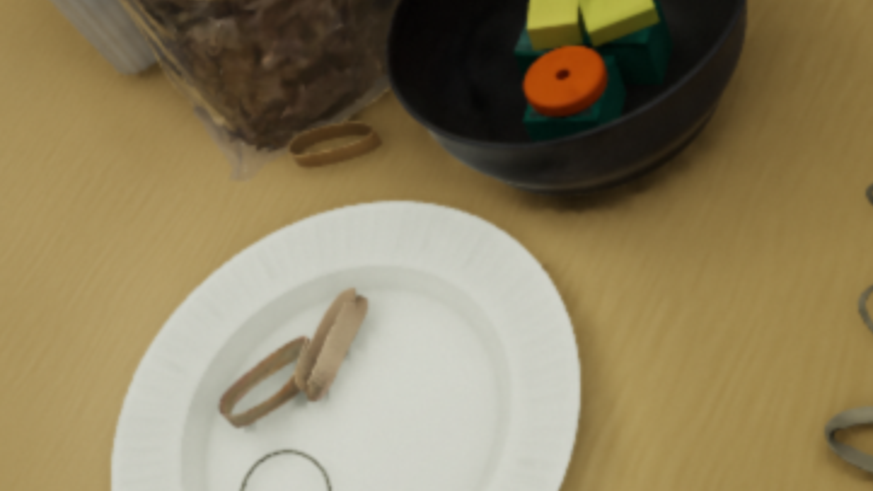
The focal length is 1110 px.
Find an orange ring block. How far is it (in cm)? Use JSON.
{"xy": [569, 90], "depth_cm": 50.8}
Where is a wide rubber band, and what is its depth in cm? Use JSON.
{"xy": [835, 422], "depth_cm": 41.5}
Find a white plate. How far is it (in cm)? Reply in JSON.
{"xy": [407, 460], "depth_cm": 48.3}
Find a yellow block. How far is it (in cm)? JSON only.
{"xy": [598, 8], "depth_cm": 52.0}
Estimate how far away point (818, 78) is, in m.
0.51
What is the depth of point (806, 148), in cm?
49.4
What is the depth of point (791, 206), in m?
0.48
